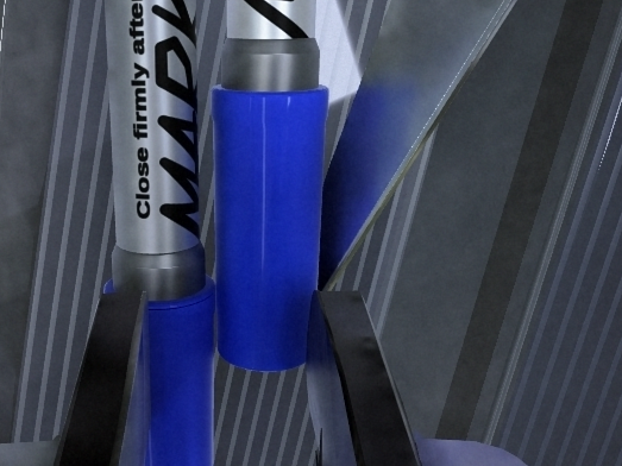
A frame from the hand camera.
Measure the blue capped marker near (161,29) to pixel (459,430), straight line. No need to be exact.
That's roughly 11 cm.
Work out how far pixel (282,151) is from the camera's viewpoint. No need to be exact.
I'd estimate 10 cm.
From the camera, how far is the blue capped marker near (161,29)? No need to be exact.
Roughly 10 cm.
